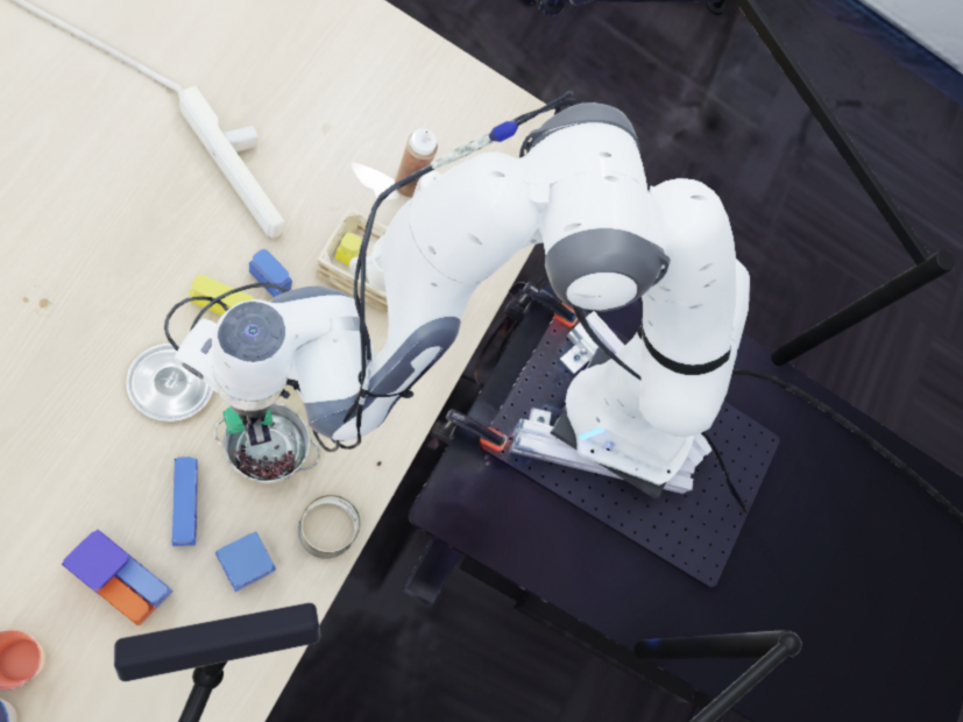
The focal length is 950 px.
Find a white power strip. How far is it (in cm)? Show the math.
Position in the image: (267, 220)
Edge pixels: (182, 91), (282, 234)
Span in pixels = √((282 - 182)² + (234 - 91)²) = 174 px
Physical span ≈ 26.9 cm
Distance from the camera = focal length · physical span / span in pixels = 950 · 26.9 / 174 = 146.9 cm
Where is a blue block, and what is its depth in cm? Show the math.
Position in the image: (143, 586)
Edge pixels: (124, 566), (164, 599)
Span in pixels = √((164 - 124)² + (599 - 566)²) = 52 px
Physical span ≈ 7.2 cm
Distance from the camera = focal length · physical span / span in pixels = 950 · 7.2 / 52 = 131.5 cm
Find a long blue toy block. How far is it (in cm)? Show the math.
Position in the image: (188, 465)
Edge pixels: (183, 546), (186, 456)
Span in pixels = √((186 - 183)² + (546 - 456)²) = 90 px
Physical span ≈ 12.8 cm
Distance from the camera = focal length · physical span / span in pixels = 950 · 12.8 / 90 = 135.1 cm
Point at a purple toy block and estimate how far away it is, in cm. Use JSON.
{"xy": [94, 568], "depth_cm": 125.9}
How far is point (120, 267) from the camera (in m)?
1.440
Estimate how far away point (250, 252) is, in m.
1.512
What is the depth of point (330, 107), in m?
1.619
